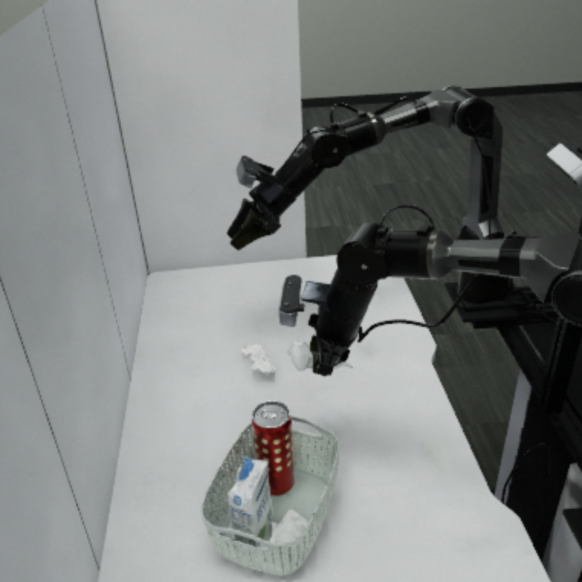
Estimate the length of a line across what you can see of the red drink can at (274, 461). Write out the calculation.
Actual span: about 15.0 cm
Endpoints: (269, 400), (277, 496)
Span in the image = sqrt((277 - 269)^2 + (496 - 400)^2) = 96 px
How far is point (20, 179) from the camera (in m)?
0.707
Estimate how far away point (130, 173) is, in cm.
140.0
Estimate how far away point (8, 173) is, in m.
0.672
